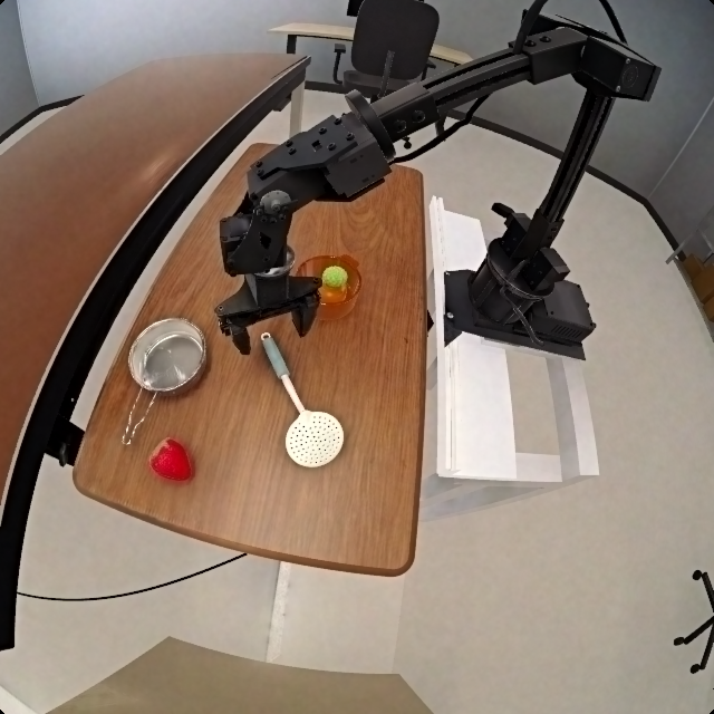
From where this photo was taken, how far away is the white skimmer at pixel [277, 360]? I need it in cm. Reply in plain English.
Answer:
From the viewpoint of this photo, the white skimmer at pixel [277, 360] is 38 centimetres away.
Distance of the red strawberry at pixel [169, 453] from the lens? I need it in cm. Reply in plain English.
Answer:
From the lens, the red strawberry at pixel [169, 453] is about 29 centimetres away.
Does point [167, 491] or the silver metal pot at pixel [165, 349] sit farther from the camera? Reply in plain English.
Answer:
Of point [167, 491] and the silver metal pot at pixel [165, 349], the one with the larger depth is the silver metal pot at pixel [165, 349].
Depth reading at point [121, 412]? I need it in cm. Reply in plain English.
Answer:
Point [121, 412] appears at a camera distance of 33 centimetres.
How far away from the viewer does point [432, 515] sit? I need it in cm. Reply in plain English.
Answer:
The range from the camera to point [432, 515] is 86 centimetres.
